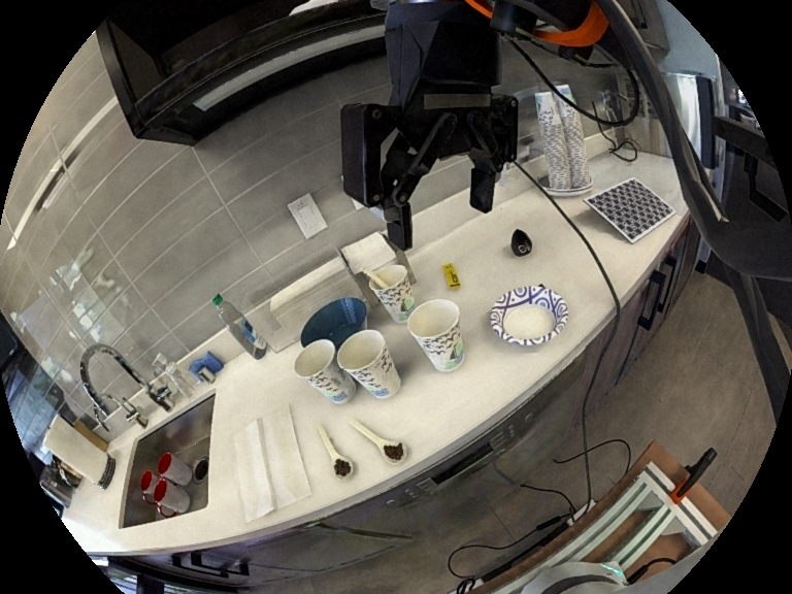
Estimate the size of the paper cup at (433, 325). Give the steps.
Actual size ~ 13.0 cm
Edges: (431, 300), (438, 370)
Size in pixels = sqrt((438 - 431)**2 + (370 - 300)**2) = 70 px
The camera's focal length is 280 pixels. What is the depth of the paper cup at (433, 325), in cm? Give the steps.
Distance from the camera = focal length * actual size / size in pixels = 280 * 13.0 / 70 = 52.0 cm
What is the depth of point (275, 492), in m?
0.39
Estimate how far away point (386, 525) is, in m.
0.49
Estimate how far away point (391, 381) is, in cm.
47.2
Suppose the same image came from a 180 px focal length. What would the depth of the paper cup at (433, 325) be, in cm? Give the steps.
Distance from the camera = focal length * actual size / size in pixels = 180 * 13.0 / 70 = 33.4 cm
